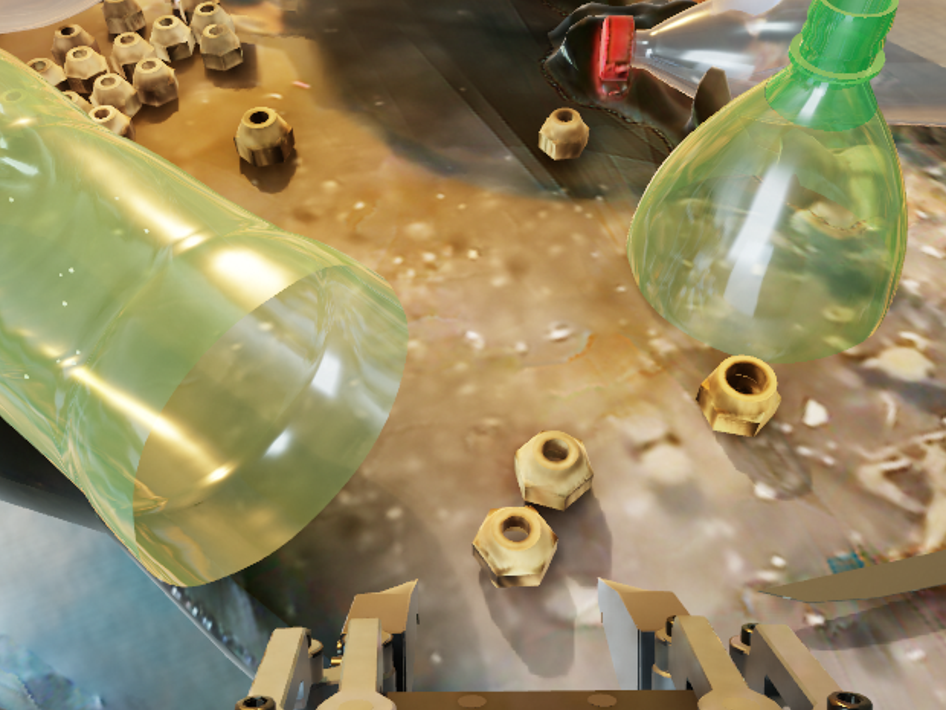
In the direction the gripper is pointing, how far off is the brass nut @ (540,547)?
approx. 4.4 cm
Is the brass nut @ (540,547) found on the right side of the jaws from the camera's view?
yes
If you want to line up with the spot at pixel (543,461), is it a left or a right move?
right
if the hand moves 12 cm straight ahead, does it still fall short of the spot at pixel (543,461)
no
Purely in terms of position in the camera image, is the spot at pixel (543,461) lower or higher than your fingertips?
higher
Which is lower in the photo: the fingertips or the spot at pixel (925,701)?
the spot at pixel (925,701)
